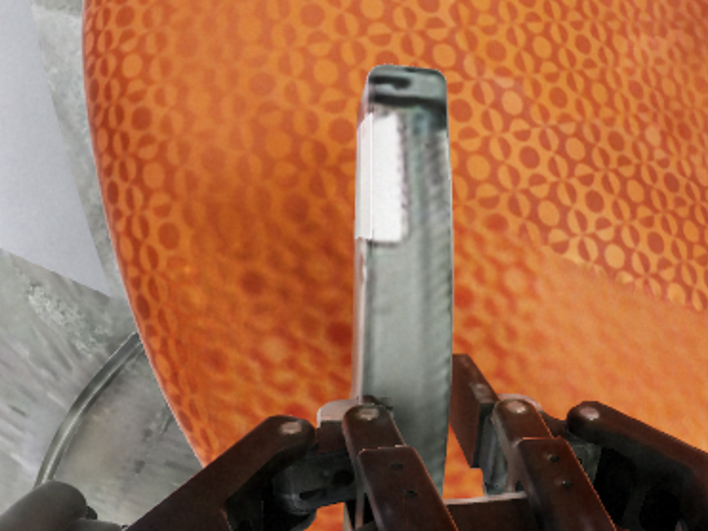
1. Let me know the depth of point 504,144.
258 mm.
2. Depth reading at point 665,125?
281 mm.
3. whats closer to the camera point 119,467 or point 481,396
Point 481,396.
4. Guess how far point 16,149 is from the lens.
669 mm.
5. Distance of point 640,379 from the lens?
236 mm.
